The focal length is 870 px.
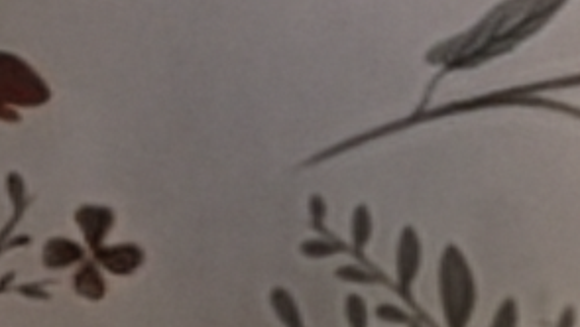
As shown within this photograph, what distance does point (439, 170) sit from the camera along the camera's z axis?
0.122 meters

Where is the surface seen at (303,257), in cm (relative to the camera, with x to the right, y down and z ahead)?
(0.2, 1.3, 12.3)

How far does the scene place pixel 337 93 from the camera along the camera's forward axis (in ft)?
0.404

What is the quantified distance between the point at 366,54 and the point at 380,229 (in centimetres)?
2.5

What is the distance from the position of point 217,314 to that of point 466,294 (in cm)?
3.5

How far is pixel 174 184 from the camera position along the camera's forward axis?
125 millimetres

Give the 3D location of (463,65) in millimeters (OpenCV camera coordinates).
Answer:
(24, -14, 122)

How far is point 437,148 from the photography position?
122 millimetres

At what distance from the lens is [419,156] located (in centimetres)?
12.2

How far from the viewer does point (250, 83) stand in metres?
0.124

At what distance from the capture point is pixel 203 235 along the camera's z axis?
0.125 meters

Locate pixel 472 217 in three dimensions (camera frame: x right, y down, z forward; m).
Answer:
(0.026, 0.008, 0.121)

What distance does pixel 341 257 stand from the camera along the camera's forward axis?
0.123m

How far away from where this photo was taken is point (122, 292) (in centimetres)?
12.5
